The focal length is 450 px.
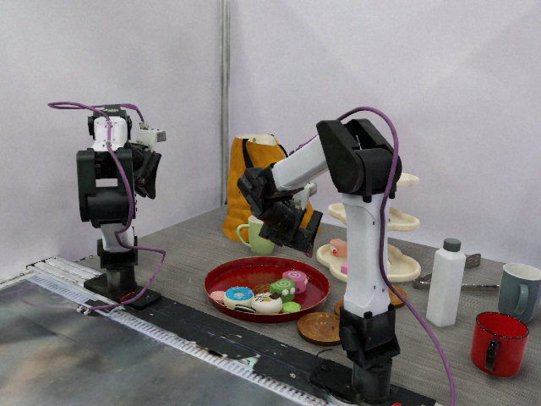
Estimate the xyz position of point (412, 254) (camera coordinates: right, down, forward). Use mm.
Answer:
(426, 153, 1356)

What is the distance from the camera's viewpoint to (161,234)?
1.447m

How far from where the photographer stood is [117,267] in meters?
1.031

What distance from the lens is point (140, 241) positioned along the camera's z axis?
54.66 inches

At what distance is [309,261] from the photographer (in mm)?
1282

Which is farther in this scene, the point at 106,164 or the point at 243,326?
the point at 243,326

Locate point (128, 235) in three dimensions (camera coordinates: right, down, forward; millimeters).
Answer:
(-304, 70, 975)

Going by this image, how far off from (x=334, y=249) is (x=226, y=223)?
37.7 centimetres

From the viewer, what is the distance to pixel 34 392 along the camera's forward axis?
746 millimetres

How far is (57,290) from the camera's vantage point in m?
1.082

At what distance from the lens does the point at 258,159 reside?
4.383ft

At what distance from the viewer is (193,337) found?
90.7 centimetres

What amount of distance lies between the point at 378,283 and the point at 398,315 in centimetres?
35.7

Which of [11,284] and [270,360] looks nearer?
[270,360]

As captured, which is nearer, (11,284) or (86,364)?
(86,364)

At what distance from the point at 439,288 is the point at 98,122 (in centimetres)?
78.1

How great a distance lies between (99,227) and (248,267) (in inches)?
18.89
